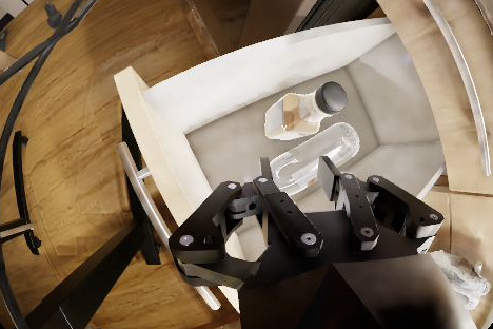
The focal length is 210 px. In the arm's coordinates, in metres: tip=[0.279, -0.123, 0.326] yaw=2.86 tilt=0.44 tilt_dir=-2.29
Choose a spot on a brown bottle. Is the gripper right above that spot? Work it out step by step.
Brown bottle: pixel (297, 114)
Spot straight below the gripper: (245, 161)
Offset right in the picture ≈ 0.051 m
Offset up in the picture ≈ 0.067 m
Picture right, in the arm's axes = (cos(yaw), sin(yaw)) = (cos(2.86), sin(2.86)) = (-0.961, 0.278)
Picture up, in the arm's axes = (-sin(yaw), cos(yaw)) = (-0.278, -0.961)
Move = offset right × picture right + offset up × picture up = 0.051 × (-0.961, 0.278) + 0.067 × (-0.278, -0.961) = (-0.068, -0.050) m
Goal = tip + move = (0.279, -0.123) + (-0.068, -0.050) = (0.211, -0.173) m
Distance to move = √((-0.068)² + (-0.050)²) = 0.084 m
Lined up (within 0.02 m)? 0.084 ≥ 0.02, so no
